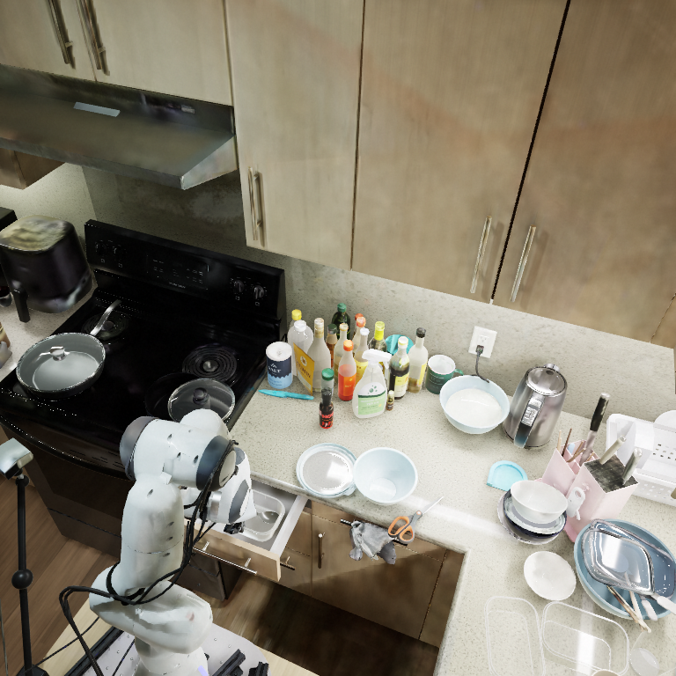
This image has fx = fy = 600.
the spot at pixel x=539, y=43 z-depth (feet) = 3.6
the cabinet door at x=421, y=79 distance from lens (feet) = 3.9
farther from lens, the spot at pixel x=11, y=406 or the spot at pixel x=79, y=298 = spot at pixel x=79, y=298
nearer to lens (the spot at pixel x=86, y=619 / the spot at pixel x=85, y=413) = spot at pixel x=86, y=619
